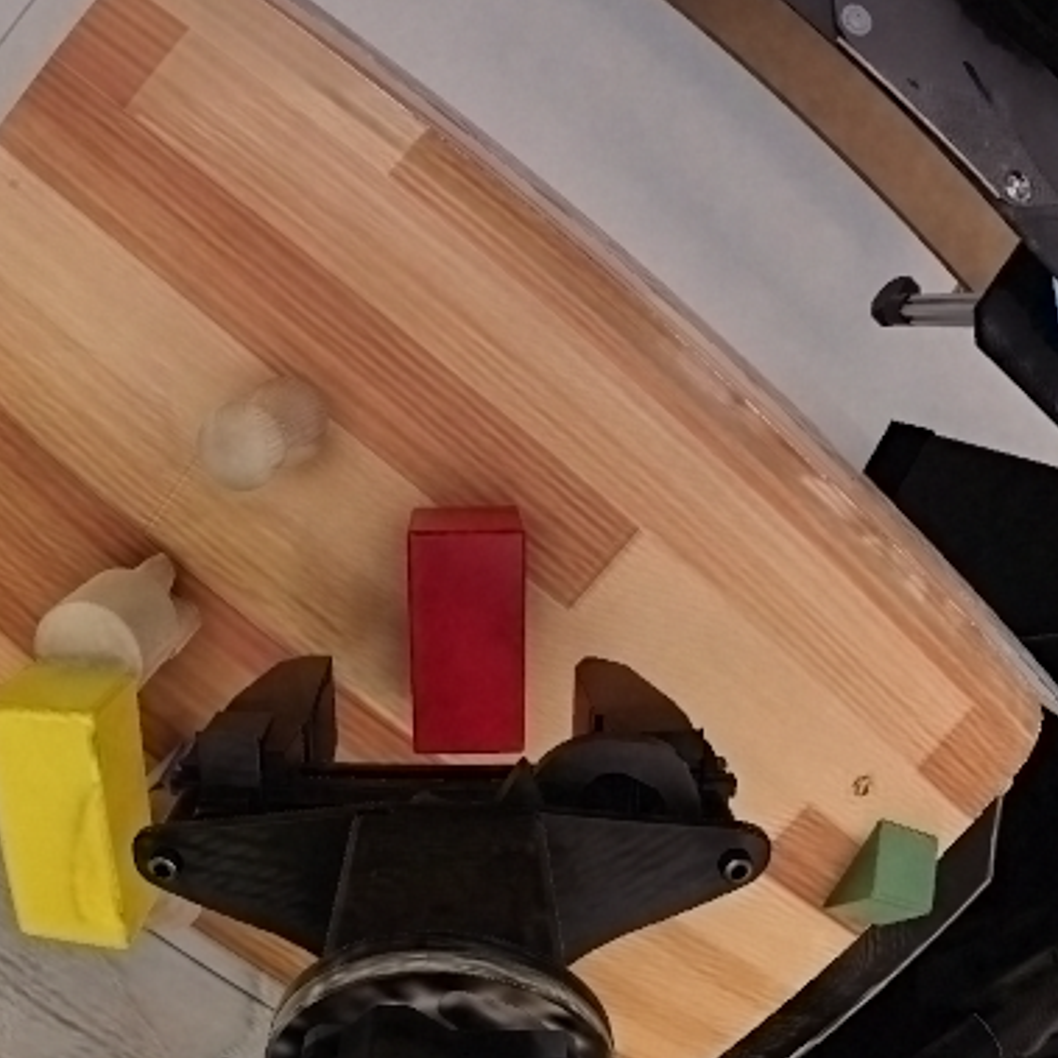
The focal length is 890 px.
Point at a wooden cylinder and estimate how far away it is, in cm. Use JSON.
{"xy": [129, 615], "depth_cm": 19.5}
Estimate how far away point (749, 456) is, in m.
0.241
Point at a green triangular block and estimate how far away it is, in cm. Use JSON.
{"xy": [897, 880], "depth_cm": 25.3}
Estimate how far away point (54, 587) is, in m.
0.246
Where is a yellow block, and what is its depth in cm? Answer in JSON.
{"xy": [96, 796], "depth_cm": 16.7}
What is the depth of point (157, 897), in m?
0.202
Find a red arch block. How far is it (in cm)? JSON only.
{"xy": [473, 637], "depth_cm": 21.9}
